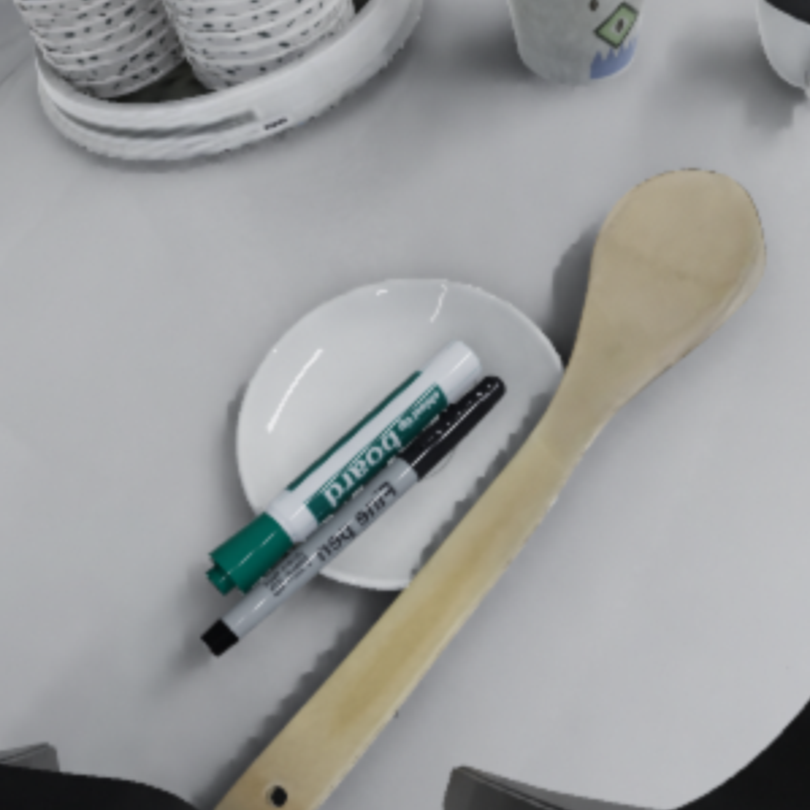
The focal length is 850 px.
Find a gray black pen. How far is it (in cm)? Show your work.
Pixel: (337, 535)
Edges: (209, 649), (410, 466)
Apparent size = sqrt((410 - 209)^2 + (649 - 466)^2) = 272 px
Actual size: about 8.9 cm
Depth = focal length * actual size / apparent size = 850 * 8.9 / 272 = 27.8 cm
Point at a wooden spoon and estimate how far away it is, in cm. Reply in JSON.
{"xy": [713, 239], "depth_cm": 29.1}
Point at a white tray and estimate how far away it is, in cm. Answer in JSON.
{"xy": [182, 131], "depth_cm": 39.6}
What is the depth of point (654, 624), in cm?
26.2
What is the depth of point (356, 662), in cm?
25.7
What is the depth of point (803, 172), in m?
0.325
